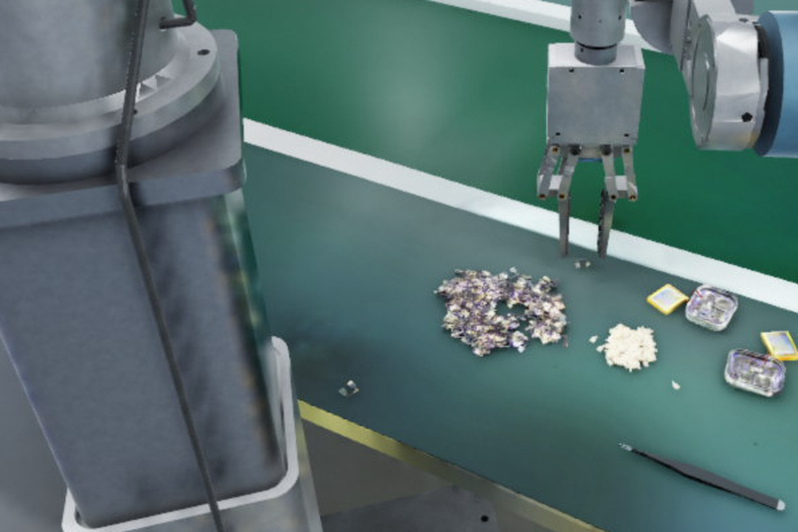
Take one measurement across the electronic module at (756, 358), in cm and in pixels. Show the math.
Actual span ≈ 4.7 cm
Endpoints: (731, 352), (784, 365)
Span in pixels = sqrt((784 - 731)^2 + (365 - 352)^2) = 55 px
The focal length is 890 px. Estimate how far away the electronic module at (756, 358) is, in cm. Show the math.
Distance = focal length * actual span / span in pixels = 890 * 4.7 / 55 = 76.1 cm
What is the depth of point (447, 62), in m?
1.31
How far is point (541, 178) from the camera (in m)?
0.85
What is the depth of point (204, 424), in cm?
51.5
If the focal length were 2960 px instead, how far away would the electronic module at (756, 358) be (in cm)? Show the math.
Distance = focal length * actual span / span in pixels = 2960 * 4.7 / 55 = 252.9 cm
